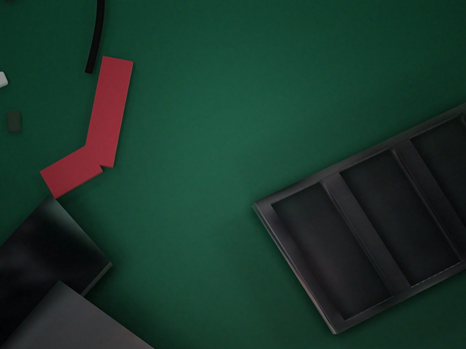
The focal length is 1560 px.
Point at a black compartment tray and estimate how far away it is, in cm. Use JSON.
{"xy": [415, 241], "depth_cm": 111.8}
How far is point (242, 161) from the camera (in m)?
1.129
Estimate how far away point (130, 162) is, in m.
1.125
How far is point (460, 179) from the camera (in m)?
1.124
